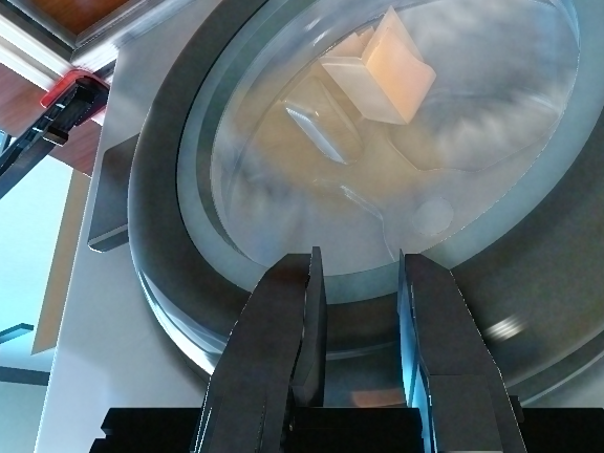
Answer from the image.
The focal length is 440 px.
Looking down the gripper's axis, the fingertips are behind the surface at column 51, row 373 by 3.9 cm.
Measured sideways from the fingers, the position of the surface at column 218, row 246 is 5.8 cm left.
For the fingertips to be even with the surface at column 218, row 246, the arm must advance 4.7 cm.
With the gripper as reference, the surface at column 199, row 6 sits to the left.
In the gripper's forward direction, the gap from the tips to the surface at column 199, row 6 measures 25.8 cm.
To grasp the surface at column 51, row 373, the jaws have to slide left.
